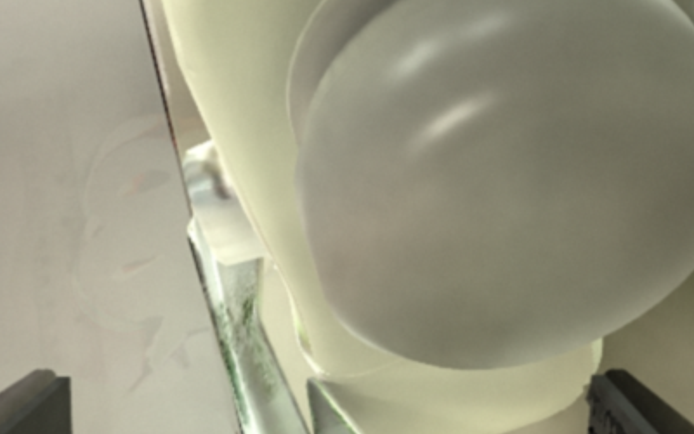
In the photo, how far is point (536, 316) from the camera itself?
0.679 feet

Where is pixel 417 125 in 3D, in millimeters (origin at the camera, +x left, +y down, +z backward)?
(-11, -14, -171)

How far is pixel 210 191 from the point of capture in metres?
0.28

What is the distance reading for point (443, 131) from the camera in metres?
0.17

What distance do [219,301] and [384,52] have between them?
174 millimetres

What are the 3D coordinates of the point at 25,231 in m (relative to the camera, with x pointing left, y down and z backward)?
(0.136, 0.006, -0.480)

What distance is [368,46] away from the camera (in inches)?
7.49

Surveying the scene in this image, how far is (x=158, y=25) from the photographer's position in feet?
1.79

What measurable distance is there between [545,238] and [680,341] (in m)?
0.21

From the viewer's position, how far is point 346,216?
0.592ft

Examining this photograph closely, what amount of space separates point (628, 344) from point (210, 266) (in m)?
0.14

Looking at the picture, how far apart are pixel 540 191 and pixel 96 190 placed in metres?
0.34

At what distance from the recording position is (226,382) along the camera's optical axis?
409 millimetres

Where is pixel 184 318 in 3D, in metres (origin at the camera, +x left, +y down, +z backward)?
(0.062, 0.039, -0.432)

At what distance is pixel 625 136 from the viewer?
177mm

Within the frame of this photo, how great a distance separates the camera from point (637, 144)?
0.588 feet

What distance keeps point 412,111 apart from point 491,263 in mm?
35

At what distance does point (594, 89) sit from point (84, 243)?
334 mm
